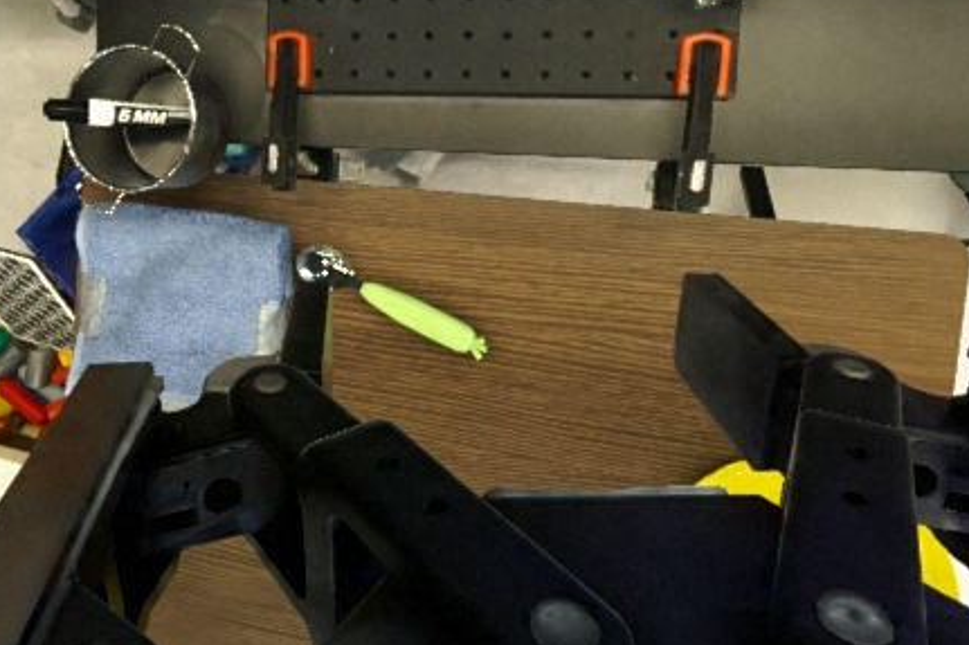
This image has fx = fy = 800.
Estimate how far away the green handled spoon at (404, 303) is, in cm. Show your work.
Real span ≈ 14.8 cm
Edge pixels: (299, 254), (483, 341)
Span in pixels = √((483 - 299)² + (341 - 254)²) = 204 px
Depth = focal length · real span / span in pixels = 800 · 14.8 / 204 = 58.0 cm
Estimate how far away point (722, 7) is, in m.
0.487
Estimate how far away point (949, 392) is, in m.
0.509
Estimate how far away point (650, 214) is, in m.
0.545
